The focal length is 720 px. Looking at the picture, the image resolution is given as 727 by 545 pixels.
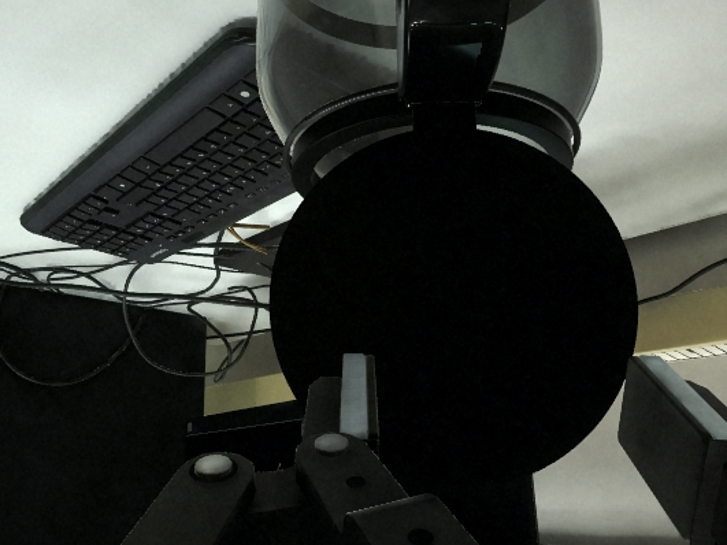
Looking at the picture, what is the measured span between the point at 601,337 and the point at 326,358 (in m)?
0.086

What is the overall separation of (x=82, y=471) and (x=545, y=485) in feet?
2.103

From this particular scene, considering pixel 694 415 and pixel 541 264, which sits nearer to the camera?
pixel 694 415

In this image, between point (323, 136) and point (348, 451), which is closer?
point (348, 451)

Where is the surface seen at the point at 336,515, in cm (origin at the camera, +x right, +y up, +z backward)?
(-0.4, -3.4, -10.0)

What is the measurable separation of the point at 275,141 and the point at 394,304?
0.357 meters

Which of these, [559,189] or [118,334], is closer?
[559,189]

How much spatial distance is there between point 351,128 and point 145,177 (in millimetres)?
409

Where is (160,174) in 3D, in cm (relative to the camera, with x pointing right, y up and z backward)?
(-17.3, 8.4, -61.4)

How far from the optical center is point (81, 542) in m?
1.004

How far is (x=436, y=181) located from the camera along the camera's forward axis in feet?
0.784

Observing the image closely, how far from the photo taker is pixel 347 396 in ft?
0.453

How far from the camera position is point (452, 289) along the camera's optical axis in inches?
9.09

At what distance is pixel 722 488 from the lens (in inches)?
4.82

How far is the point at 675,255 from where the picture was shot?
0.852 meters

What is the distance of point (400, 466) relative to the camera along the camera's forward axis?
0.727 feet

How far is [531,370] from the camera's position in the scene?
0.226 m

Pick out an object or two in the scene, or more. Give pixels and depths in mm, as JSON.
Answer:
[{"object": "black keyboard", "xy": [212, 156], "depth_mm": 582}]
